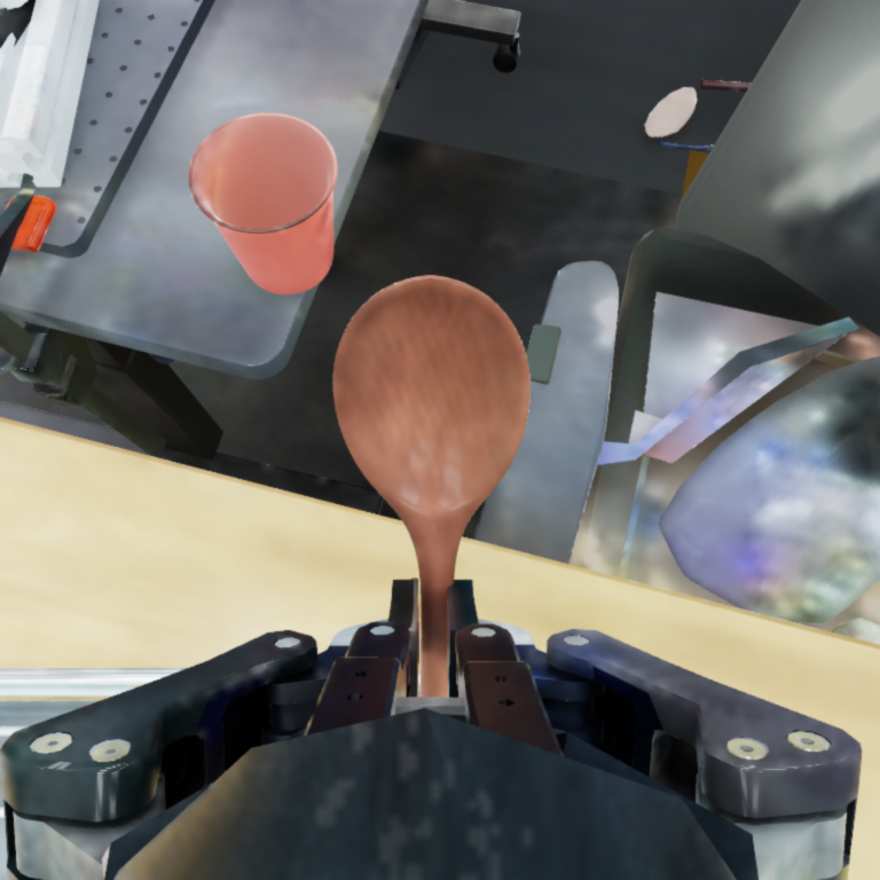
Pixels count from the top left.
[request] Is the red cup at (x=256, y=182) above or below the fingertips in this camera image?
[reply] Above.
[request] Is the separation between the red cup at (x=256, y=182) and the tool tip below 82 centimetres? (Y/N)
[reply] Y.
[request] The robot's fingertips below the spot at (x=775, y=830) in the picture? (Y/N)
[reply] N.
